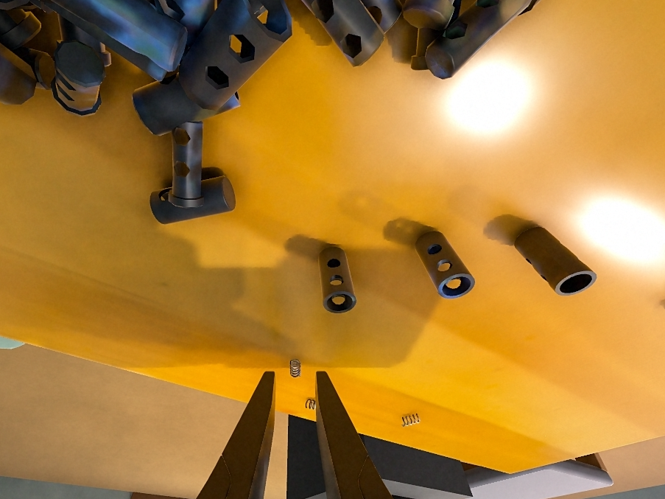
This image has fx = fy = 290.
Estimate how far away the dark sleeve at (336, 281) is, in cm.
8.3
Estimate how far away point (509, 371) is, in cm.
13.3
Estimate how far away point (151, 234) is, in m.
0.083
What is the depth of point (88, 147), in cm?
6.7
